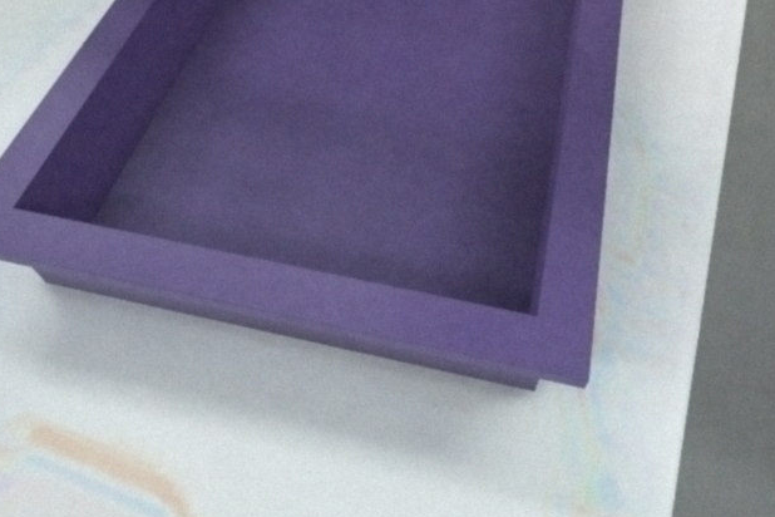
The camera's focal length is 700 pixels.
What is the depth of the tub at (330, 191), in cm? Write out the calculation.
Actual span ~ 27.6 cm
Opposite edges: (59, 76), (610, 136)
Span in the image = sqrt((610 - 59)**2 + (136 - 76)**2) = 554 px
Distance from the camera = focal length * actual span / span in the image = 700 * 27.6 / 554 = 34.9 cm
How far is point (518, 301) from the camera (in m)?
0.337
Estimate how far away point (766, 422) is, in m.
1.046
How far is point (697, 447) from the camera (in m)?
1.027
